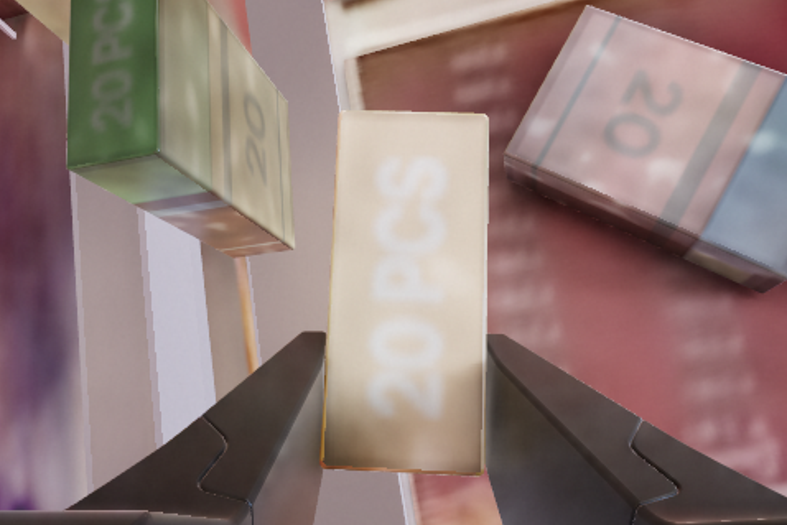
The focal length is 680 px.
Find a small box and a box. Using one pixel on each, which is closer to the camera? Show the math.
Small box: at (692, 167), depth: about 19.2 cm
Box: at (417, 325), depth: about 9.9 cm
Comparison: 9.9 < 19.2
Closer to the camera: box
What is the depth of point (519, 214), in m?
0.225
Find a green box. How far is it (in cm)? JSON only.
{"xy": [211, 124], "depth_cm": 17.2}
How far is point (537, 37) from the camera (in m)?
0.236
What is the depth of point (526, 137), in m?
0.205
